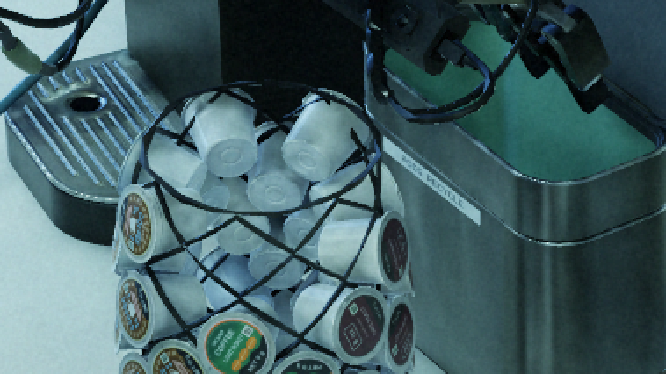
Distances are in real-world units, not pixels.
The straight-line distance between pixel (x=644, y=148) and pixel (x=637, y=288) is 0.09 meters.
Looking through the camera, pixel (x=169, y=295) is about 2.77 meters away.
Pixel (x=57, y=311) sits 3.09 meters from the camera.
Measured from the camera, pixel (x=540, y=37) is 2.81 meters away.
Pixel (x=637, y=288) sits 2.90 meters from the camera.
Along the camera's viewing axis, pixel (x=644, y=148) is 2.90 meters out.
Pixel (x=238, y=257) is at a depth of 2.90 meters.
